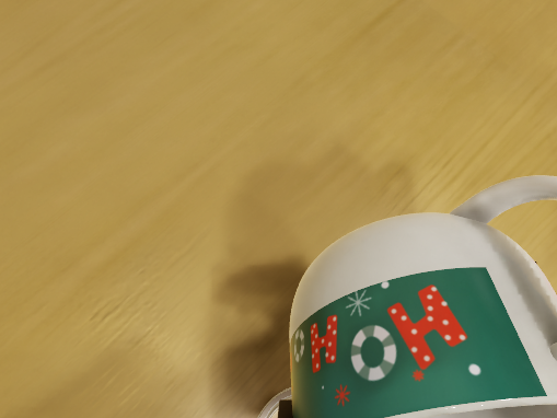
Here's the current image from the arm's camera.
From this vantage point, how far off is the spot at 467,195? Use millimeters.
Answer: Approximately 344mm
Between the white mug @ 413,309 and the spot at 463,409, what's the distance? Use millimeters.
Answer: Approximately 32mm
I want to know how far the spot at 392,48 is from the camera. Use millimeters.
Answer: Approximately 386mm
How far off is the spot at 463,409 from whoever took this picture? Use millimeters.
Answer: Approximately 91mm
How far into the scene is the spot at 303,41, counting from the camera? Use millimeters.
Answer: Approximately 387mm
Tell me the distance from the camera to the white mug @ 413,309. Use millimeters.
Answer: Approximately 114mm
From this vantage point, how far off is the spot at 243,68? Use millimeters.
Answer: Approximately 378mm
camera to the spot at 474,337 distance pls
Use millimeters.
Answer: Approximately 103mm
